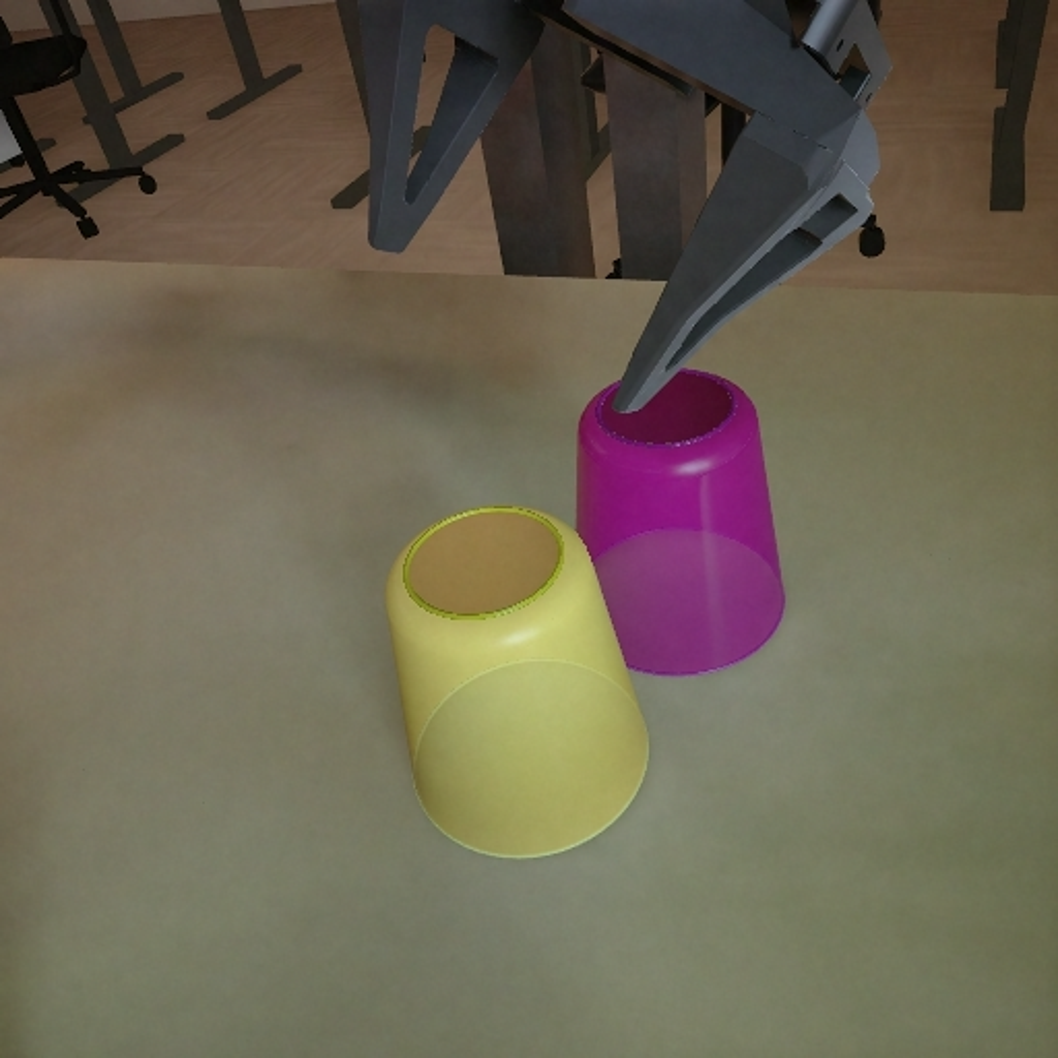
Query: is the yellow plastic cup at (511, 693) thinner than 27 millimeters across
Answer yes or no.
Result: No.
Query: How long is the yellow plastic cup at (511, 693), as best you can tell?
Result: 102 millimeters.
